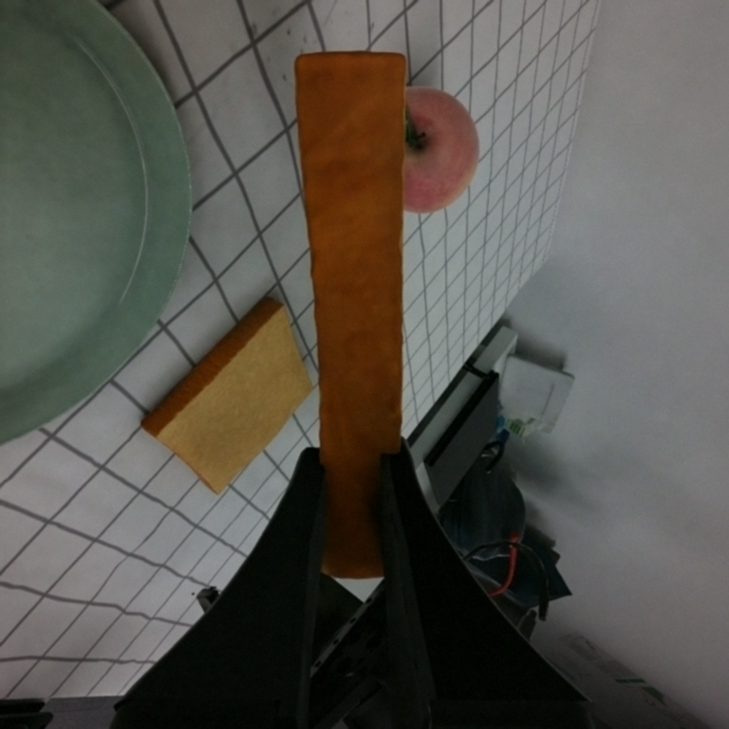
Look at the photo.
[request] How far away from the viewer does the white box at column 534, row 382 sit? Report lengths in mm.
[reply] 1212
[request] Which of pixel column 412, row 521 and pixel column 95, row 601 is the camera farther from?
[reply] pixel column 95, row 601
[request] Compared to pixel column 360, row 702, how much farther from the lens is pixel column 420, row 250? Report lengths in mm.
[reply] 246
[request] From the camera's point of view, is pixel column 239, row 525 or pixel column 545, row 556 farther away?
[reply] pixel column 545, row 556
[request] Does the gap between the lens and pixel column 387, row 364 exceed 200mm? Yes or no?
[reply] No.
[request] So how far is pixel column 420, row 250 from the white box at column 534, row 382? Report lengths in mm.
[reply] 760
